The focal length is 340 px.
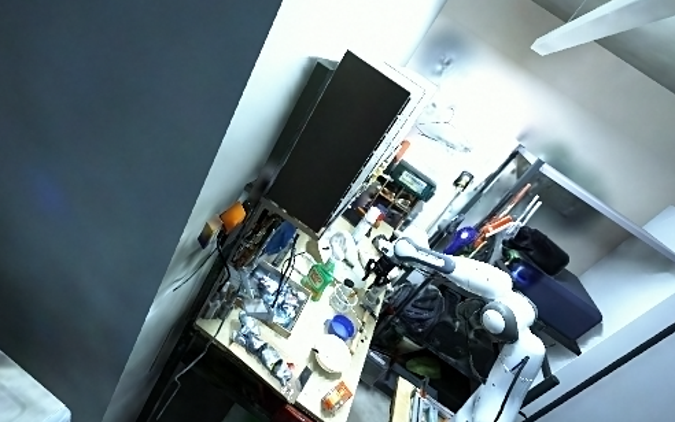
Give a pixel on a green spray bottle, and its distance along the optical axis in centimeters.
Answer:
[320, 276], 142.9 centimeters

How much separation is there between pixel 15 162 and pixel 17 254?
0.277 metres

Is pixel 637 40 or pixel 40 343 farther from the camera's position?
pixel 637 40

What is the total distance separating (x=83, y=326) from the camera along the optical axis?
3.087ft

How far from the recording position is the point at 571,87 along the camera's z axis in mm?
1902

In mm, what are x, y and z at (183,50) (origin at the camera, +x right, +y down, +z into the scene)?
(-259, -272, 566)

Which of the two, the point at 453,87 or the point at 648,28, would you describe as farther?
the point at 453,87

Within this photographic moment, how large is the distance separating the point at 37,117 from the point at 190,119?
0.381m

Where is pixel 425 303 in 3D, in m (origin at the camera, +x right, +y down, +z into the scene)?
(0.548, 0.566, 2.091)

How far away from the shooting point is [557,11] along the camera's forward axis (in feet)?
5.673

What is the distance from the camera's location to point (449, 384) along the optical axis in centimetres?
248.6

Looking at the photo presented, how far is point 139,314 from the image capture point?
851 mm

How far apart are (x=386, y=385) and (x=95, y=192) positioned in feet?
7.246

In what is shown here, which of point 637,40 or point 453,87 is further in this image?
point 453,87

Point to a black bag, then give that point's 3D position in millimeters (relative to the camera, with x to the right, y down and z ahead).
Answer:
(545,261), at (1119, 266, 1803)

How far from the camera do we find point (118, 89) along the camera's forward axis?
2.079 ft

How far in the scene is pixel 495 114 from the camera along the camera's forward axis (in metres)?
2.068

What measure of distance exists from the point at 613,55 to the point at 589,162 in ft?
1.963

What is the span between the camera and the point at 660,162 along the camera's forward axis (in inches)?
75.00
